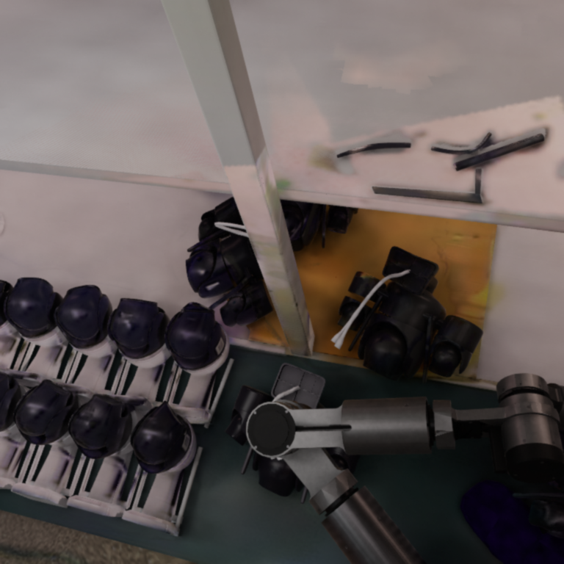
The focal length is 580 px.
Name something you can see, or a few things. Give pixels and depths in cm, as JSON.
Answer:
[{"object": "upright post", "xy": [205, 52], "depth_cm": 40.9}]

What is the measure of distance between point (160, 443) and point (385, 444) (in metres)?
0.41

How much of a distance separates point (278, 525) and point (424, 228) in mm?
604

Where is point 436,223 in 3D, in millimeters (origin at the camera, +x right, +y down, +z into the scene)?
(301, -114, 1122)

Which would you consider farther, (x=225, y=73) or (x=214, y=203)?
(x=214, y=203)

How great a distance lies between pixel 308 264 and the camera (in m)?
1.12

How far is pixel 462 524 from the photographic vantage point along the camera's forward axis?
0.91 meters

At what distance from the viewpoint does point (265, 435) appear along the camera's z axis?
66.0 centimetres

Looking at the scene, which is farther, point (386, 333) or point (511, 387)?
point (386, 333)

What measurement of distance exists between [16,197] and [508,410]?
114.5cm

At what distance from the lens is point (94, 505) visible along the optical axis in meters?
0.92

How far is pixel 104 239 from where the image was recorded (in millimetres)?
1224

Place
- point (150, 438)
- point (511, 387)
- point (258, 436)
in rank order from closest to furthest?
point (511, 387) < point (258, 436) < point (150, 438)

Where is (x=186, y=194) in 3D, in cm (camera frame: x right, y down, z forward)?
(-20.5, -18.7, 124.1)

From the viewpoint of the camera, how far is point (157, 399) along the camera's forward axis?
41.82 inches

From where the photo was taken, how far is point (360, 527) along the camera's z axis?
0.63m

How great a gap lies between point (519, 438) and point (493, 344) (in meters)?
0.48

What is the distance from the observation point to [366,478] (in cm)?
95.6
